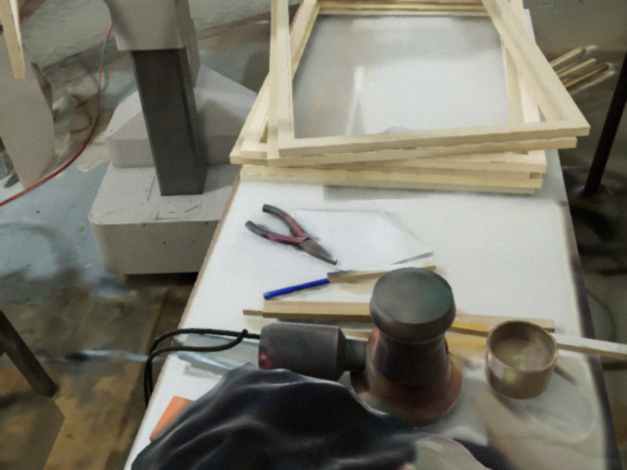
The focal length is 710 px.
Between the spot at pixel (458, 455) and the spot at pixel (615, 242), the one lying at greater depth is the spot at pixel (615, 242).
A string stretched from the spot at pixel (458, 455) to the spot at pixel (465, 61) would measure 3.0ft.
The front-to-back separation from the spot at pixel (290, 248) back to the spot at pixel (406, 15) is 1.8ft.
